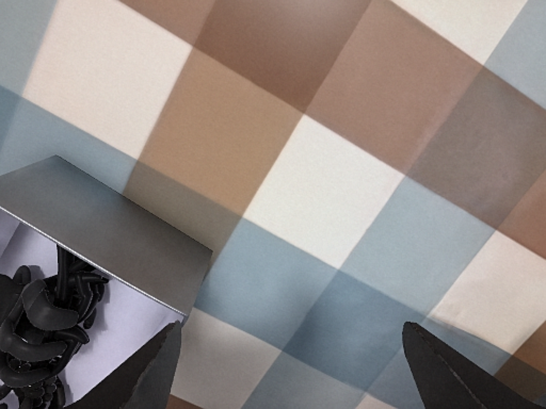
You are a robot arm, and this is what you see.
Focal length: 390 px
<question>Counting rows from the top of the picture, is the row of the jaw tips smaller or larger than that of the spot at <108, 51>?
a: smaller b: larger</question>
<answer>b: larger</answer>
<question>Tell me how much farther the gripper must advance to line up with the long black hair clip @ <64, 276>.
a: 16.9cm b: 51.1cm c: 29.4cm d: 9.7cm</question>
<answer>d: 9.7cm</answer>
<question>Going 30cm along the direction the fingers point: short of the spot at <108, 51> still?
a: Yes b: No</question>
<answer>b: No</answer>
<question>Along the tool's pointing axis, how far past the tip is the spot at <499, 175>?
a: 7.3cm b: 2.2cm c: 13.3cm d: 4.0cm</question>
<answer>c: 13.3cm</answer>
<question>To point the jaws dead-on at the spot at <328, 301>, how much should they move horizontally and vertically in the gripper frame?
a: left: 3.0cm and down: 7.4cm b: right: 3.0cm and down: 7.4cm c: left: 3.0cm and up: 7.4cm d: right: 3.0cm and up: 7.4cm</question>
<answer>b: right: 3.0cm and down: 7.4cm</answer>
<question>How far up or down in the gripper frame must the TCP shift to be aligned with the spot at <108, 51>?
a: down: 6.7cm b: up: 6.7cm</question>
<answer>b: up: 6.7cm</answer>
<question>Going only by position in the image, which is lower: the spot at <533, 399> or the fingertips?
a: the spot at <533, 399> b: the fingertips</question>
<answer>a: the spot at <533, 399></answer>
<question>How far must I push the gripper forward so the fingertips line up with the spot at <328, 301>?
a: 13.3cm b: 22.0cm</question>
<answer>a: 13.3cm</answer>
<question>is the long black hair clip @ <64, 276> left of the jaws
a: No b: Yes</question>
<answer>b: Yes</answer>
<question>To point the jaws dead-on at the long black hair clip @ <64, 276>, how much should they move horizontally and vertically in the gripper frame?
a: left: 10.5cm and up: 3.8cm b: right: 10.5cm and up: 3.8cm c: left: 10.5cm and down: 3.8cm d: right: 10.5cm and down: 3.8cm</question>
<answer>c: left: 10.5cm and down: 3.8cm</answer>
